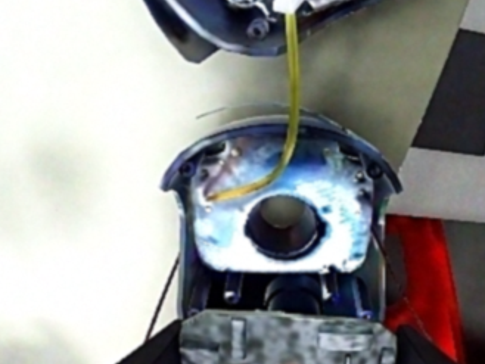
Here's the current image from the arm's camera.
How much farther forward along the approach axis is the black housing at 239,246 than the fingertips? Answer: 5.3 cm
What left-right shift would put the TCP in line with the black housing at 239,246? Answer: left 1.9 cm
